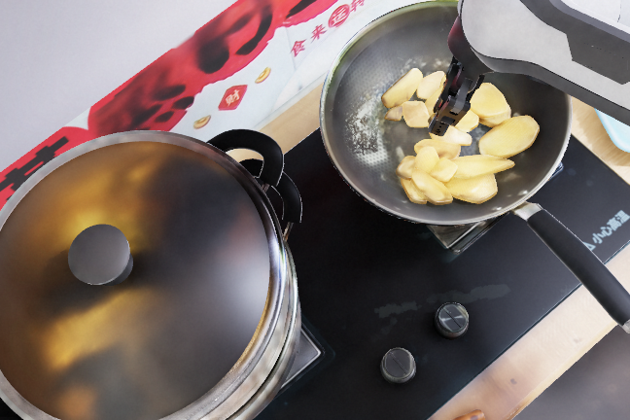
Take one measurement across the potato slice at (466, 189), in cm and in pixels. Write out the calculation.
Real size ≈ 6.0 cm
Edge pixels: (449, 191), (496, 188)
Size in pixels = √((496 − 449)² + (191 − 188)²) = 47 px
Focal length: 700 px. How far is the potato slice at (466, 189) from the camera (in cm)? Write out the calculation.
Depth = focal length × real size / size in pixels = 700 × 6.0 / 47 = 89.4 cm
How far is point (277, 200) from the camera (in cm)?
104.7
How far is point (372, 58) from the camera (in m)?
0.982
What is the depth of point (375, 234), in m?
1.009
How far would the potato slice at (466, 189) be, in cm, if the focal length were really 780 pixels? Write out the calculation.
Depth = focal length × real size / size in pixels = 780 × 6.0 / 47 = 99.6 cm
